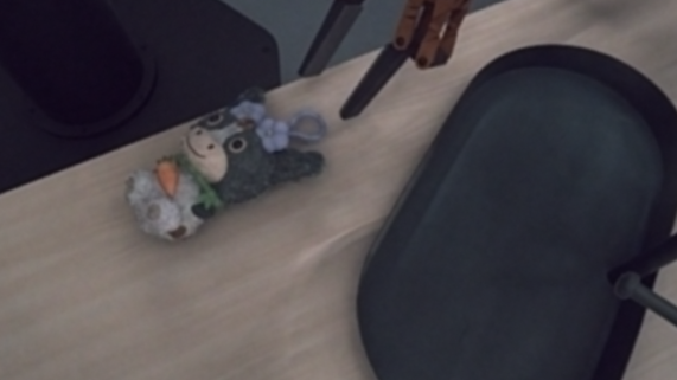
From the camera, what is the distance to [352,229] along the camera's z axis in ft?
1.211

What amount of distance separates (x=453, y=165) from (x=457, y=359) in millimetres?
134

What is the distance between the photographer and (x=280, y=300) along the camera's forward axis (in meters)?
0.350

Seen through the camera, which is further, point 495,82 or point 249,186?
point 495,82

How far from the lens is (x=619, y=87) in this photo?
405 millimetres

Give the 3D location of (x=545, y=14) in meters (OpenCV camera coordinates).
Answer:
(0.182, -0.156, 0.445)

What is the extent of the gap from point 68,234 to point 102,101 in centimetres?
34.2

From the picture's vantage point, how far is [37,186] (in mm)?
382

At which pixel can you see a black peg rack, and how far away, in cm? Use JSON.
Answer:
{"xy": [487, 284], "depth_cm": 35.3}

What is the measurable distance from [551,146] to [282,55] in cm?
93.5

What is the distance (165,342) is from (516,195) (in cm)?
26.1

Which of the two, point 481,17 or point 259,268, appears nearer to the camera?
point 259,268

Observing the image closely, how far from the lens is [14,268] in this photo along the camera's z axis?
357 mm

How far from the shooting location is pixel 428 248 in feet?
1.189

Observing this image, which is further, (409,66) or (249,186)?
(409,66)

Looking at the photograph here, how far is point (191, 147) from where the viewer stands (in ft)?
1.106

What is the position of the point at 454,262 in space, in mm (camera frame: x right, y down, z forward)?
(78, 47, 359)

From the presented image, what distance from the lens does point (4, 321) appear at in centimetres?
34.4
